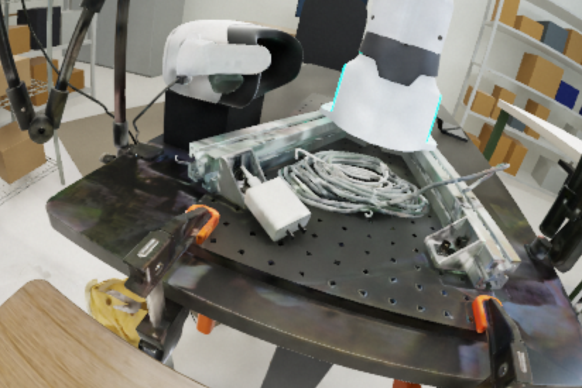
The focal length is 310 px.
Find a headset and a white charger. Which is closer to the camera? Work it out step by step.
Headset: pixel (208, 65), depth ≈ 28.2 cm
White charger: pixel (274, 215), depth ≈ 25.3 cm
Comparison: 25.3 < 28.2
Closer to the camera: white charger
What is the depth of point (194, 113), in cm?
36.0
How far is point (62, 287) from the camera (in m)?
0.85
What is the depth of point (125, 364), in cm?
15.1
